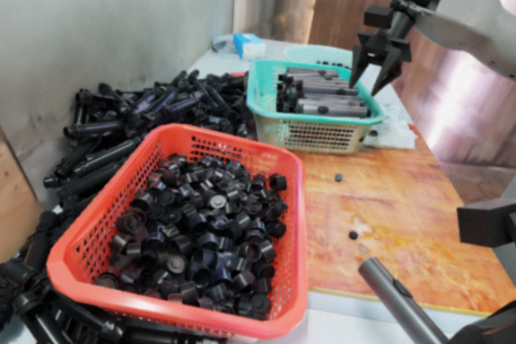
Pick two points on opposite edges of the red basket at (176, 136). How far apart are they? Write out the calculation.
Physical size ≈ 25.6 cm
Opposite edges: (88, 205), (306, 252)
Apparent size = √((306 − 88)² + (252 − 205)²) = 223 px
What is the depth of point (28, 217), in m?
0.460
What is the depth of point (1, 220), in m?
0.417
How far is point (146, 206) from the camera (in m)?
0.429
